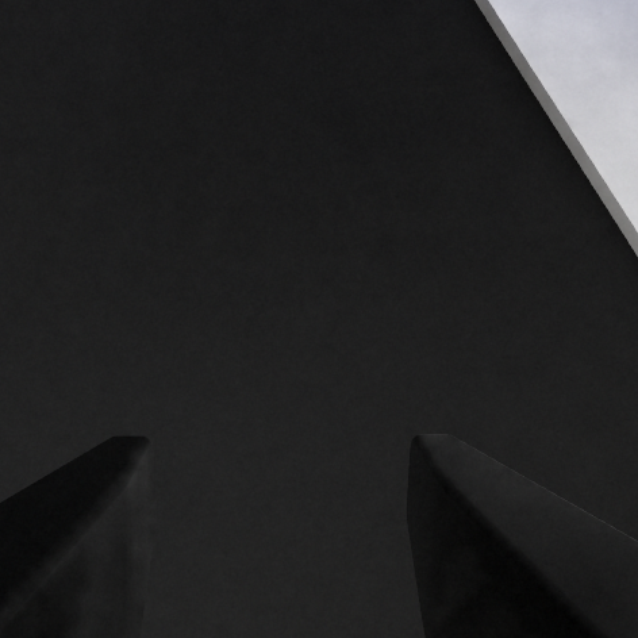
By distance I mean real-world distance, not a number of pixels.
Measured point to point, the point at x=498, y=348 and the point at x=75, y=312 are 0.10 m apart.
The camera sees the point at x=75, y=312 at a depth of 0.19 m.
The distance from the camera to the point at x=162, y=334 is 0.19 m.
